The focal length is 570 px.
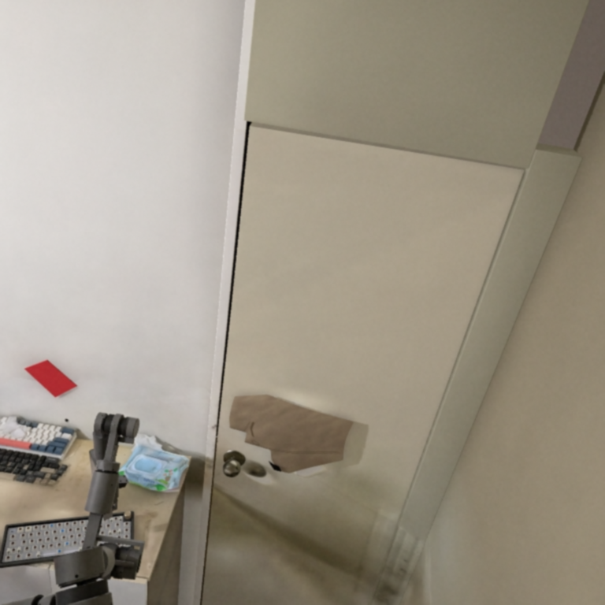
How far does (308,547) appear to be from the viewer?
1.940 metres

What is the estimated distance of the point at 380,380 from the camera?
155.8cm

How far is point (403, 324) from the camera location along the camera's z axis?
4.800 ft

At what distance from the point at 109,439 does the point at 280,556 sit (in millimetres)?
965

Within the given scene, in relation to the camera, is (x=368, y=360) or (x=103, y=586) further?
(x=368, y=360)

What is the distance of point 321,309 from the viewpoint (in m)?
1.448

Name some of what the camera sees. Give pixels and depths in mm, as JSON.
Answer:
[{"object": "blue green wet wipes pack", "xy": [155, 474], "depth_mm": 1684}, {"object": "white blue keyboard", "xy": [50, 447], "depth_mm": 1724}, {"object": "white tissue", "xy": [16, 428], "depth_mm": 1751}]

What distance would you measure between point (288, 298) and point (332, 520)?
0.853m

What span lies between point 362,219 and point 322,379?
481mm

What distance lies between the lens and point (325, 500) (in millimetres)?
1815

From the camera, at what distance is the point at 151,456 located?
1.748 meters

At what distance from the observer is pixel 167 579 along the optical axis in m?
1.820

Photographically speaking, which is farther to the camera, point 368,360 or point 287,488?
point 287,488

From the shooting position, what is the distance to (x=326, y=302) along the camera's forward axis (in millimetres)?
1436

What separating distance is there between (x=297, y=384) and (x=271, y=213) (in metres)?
0.511

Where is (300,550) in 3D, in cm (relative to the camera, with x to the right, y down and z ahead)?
(-0.7, 85.1, 194.8)

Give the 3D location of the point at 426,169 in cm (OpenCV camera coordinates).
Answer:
(27.4, -29.3, 125.2)

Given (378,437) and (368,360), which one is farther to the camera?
(378,437)
